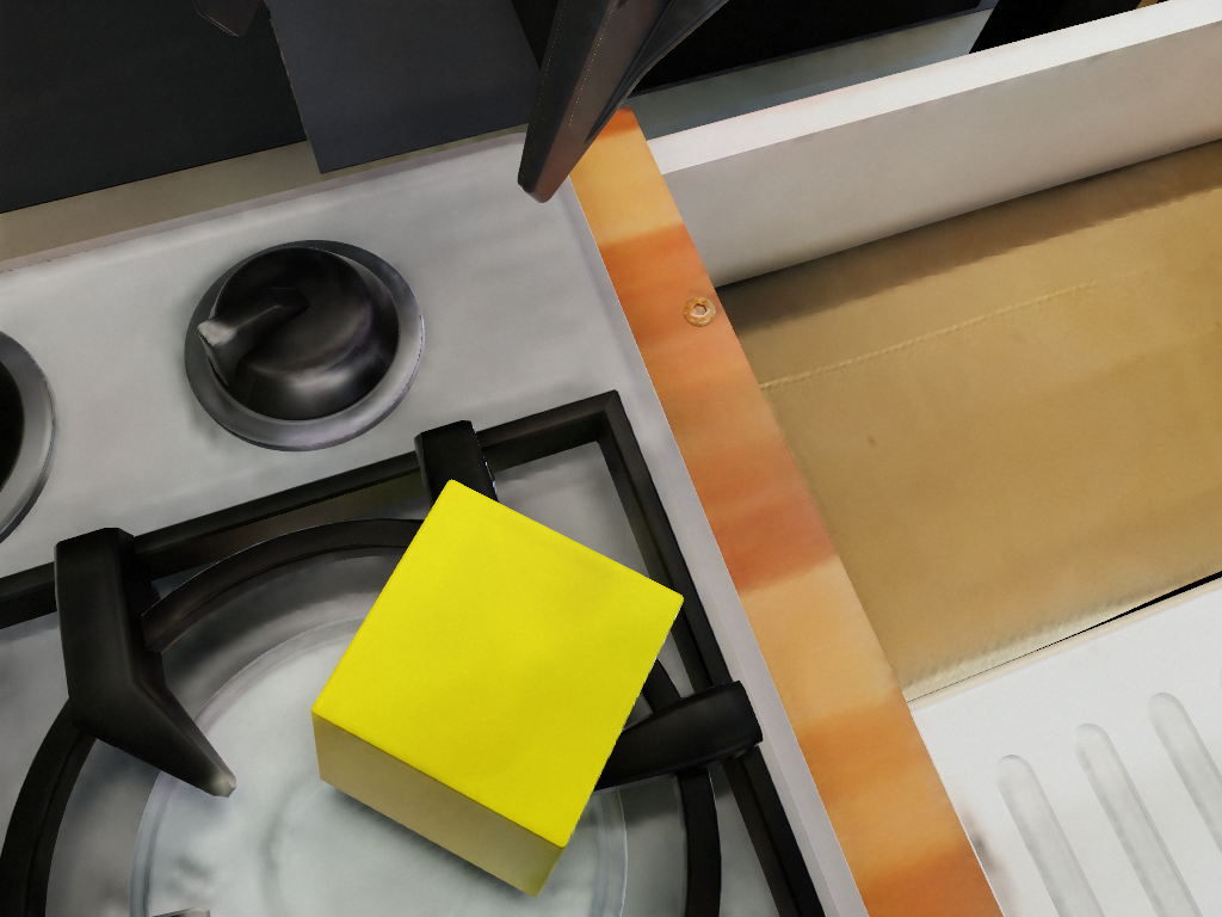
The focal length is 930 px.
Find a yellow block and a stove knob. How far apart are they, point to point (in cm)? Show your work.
Yellow block: pixel (440, 726), depth: about 13.0 cm
Stove knob: pixel (312, 362), depth: about 18.1 cm
Gap across the image: about 6.6 cm
Depth gap = 18.1 - 13.0 = 5.1 cm
Distance = sqrt(gap across the image^2 + depth gap^2) = sqrt(6.6^2 + 5.1^2) = 8.3 cm
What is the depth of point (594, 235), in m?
0.228
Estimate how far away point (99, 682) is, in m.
0.151
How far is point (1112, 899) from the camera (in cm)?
18.2
